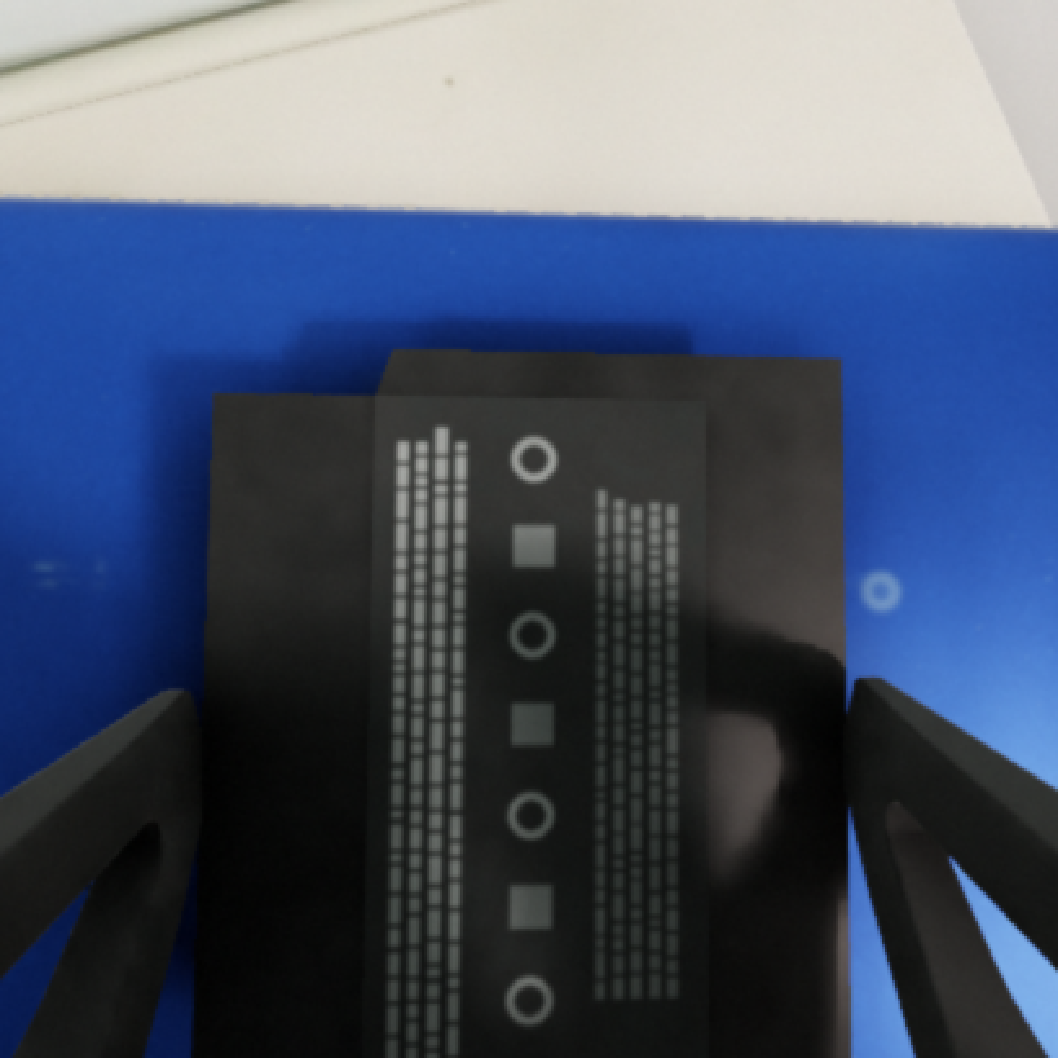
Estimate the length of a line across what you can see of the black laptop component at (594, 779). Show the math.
True size ≈ 7.9 cm
Endpoints: (202, 779), (843, 779)
Apparent size = 843 − 202 = 641 px
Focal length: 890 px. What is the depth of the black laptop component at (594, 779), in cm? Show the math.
Distance = focal length × true size / apparent size = 890 × 7.9 / 641 = 11.0 cm
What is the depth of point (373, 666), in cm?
11.0
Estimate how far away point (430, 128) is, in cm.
16.0
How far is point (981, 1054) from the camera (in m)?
0.09
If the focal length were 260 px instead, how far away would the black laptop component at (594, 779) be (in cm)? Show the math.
Distance = focal length × true size / apparent size = 260 × 7.9 / 641 = 3.2 cm
